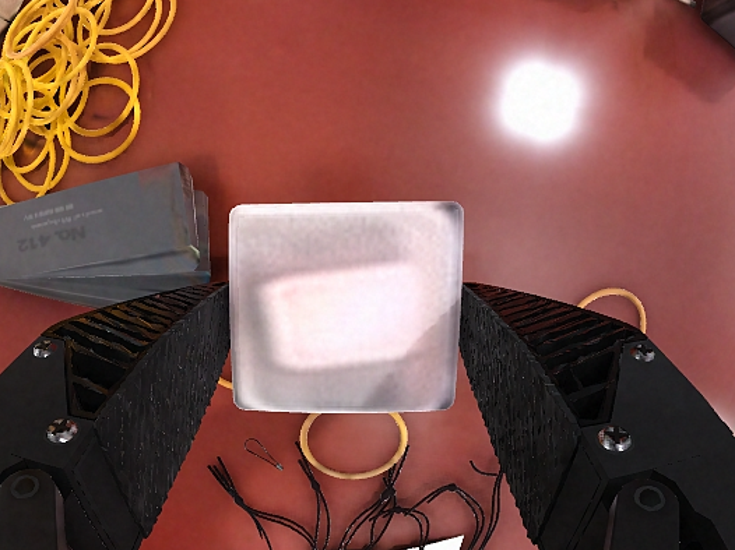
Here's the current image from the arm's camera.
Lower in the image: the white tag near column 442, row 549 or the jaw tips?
the white tag near column 442, row 549
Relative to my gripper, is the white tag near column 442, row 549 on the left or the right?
right
